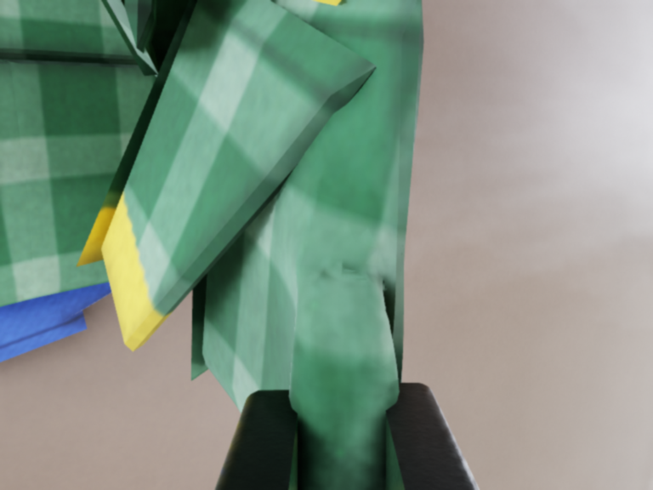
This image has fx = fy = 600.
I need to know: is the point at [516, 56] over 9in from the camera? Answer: Yes
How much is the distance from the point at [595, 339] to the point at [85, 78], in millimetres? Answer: ~581mm
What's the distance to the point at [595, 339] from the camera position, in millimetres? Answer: The camera is 630mm from the point at [595, 339].
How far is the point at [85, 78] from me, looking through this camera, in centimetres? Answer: It's about 20.4cm away.
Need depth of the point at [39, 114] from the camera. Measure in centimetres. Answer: I'd say 19.5cm.
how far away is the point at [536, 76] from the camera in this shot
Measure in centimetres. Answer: The point at [536, 76] sits about 45.8cm away.
